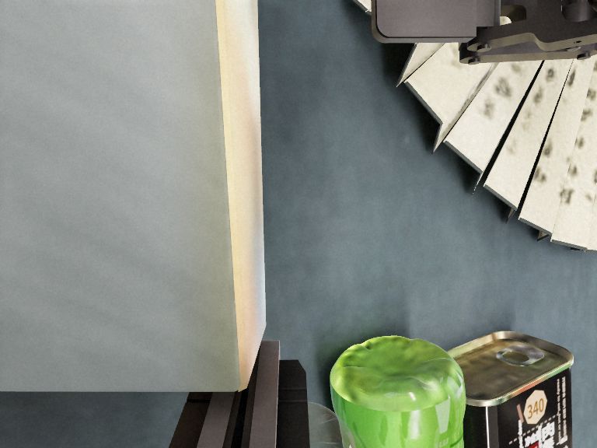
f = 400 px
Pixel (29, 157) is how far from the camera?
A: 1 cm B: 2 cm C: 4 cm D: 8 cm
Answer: D: 8 cm
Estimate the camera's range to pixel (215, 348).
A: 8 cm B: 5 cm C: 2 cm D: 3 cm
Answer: A: 8 cm
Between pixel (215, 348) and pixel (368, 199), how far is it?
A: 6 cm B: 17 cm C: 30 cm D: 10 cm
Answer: B: 17 cm
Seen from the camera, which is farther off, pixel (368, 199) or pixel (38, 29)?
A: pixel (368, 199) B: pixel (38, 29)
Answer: A: pixel (368, 199)
